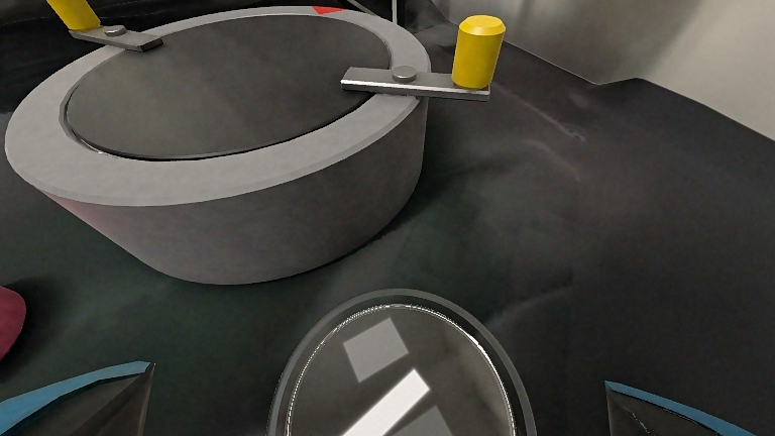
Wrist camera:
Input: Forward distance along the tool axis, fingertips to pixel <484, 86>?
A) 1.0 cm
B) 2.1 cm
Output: B
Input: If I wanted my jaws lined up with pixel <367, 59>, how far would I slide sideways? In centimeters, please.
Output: 1.0 cm to the left.
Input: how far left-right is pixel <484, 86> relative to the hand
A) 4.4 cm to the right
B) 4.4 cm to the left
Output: A
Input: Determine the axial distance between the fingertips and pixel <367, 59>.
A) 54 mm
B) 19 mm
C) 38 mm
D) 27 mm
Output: A
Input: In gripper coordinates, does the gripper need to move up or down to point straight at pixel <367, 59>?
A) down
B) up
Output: B
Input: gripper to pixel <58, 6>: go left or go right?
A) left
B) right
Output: A
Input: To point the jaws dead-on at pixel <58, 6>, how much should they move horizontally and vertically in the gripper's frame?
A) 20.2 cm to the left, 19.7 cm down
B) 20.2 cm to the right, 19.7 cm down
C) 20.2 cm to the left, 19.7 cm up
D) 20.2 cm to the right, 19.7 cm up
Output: C
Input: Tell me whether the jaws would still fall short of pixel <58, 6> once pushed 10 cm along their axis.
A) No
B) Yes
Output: A
